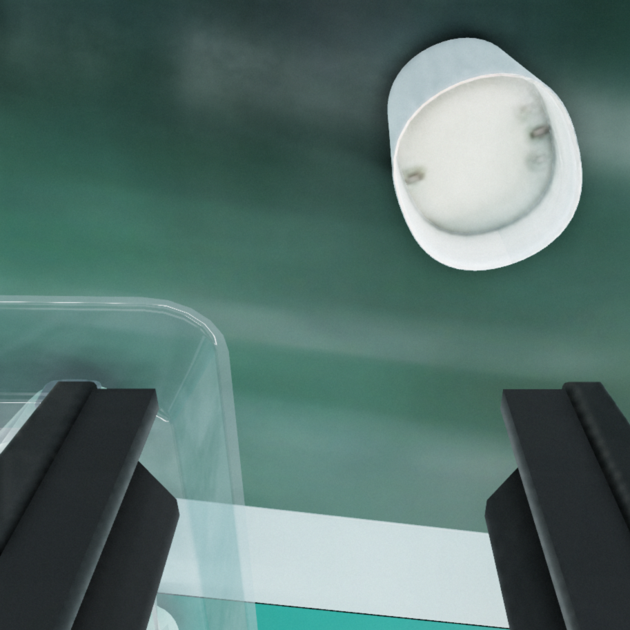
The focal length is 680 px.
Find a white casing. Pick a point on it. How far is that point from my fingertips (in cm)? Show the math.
Where the fingertips would meet: at (331, 449), depth ≈ 8.9 cm
White casing: at (490, 156), depth ≈ 11.2 cm
Ahead = object depth − fingertip depth = 11.2 − 8.9 = 2.3 cm
Right of the fingertips ≈ 2.6 cm
Down from the fingertips ≈ -4.5 cm
Distance = √(ahead² + right² + down²) = √(2.3² + 2.6² + (-4.5)²) = 5.7 cm
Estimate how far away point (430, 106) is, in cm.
10.7
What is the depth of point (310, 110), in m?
0.130
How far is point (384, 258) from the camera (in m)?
0.147
